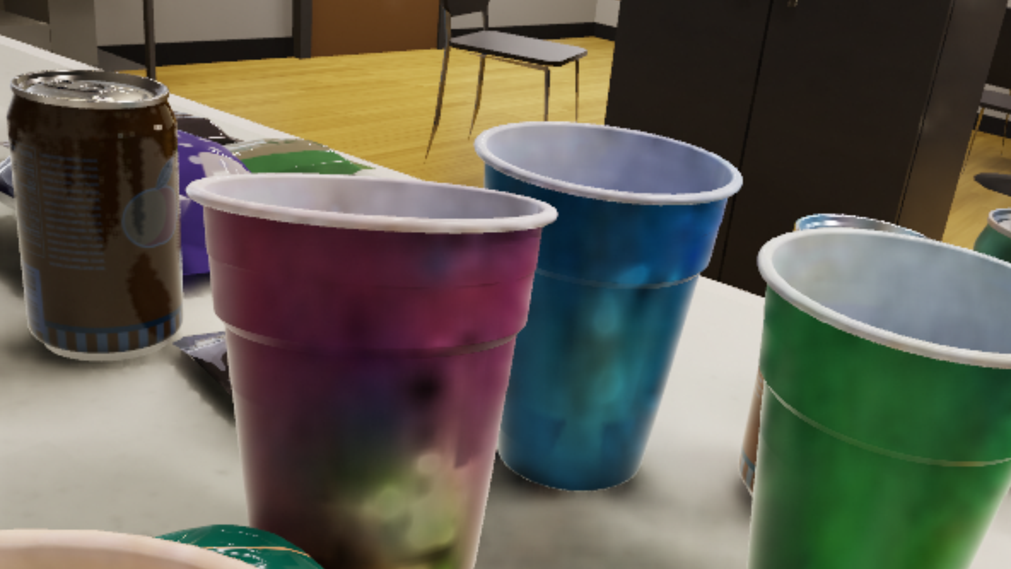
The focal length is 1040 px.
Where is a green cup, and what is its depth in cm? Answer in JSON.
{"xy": [870, 515], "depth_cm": 27.0}
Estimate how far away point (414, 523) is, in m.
0.263
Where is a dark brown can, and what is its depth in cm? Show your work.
Pixel: (113, 277)
Opposite edges: (90, 70), (101, 360)
Size in pixels = sqrt((101 - 90)^2 + (360 - 70)^2) = 290 px
Physical size ≈ 11.6 cm
Depth = focal length * physical size / size in pixels = 1040 * 11.6 / 290 = 41.6 cm
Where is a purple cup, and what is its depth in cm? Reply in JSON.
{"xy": [436, 272], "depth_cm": 24.0}
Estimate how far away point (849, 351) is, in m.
0.252
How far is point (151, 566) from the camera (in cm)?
13.4
